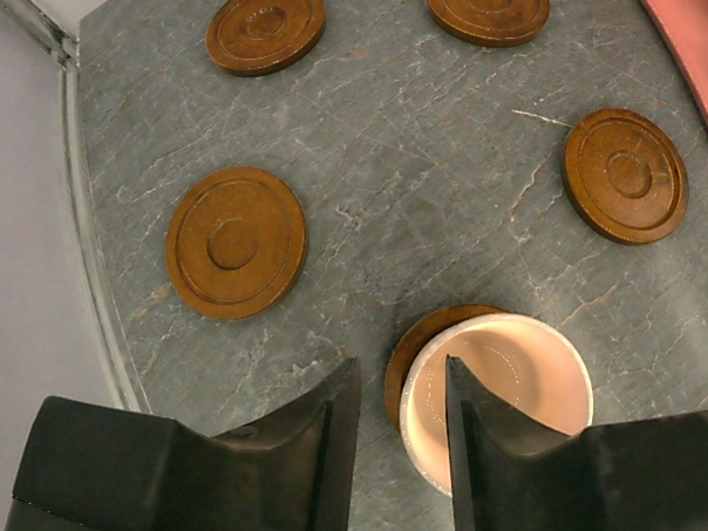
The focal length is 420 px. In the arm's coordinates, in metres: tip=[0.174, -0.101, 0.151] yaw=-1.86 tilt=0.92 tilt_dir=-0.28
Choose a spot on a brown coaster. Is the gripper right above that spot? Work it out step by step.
Brown coaster: at (462, 1)
Spot straight below the gripper: (405, 344)
Gap right in the image: about 0.054 m
Gap up in the image: about 0.278 m
Image right, in the arm's axes = (cos(yaw), sin(yaw)) = (cos(-1.86), sin(-1.86)) = (-0.285, -0.958)
Image up, in the arm's axes = (-sin(yaw), cos(yaw)) = (0.958, -0.285)
Move = gap right * image right + gap up * image up = 0.054 * (-0.285, -0.958) + 0.278 * (0.958, -0.285) = (0.251, -0.131) m
Target = tip + move = (0.174, -0.101) + (0.251, -0.131) = (0.425, -0.232) m
Length of the move = sqrt(0.251^2 + (-0.131)^2) = 0.283 m
Lined up (within 0.02 m)? 0.283 >= 0.02, so no
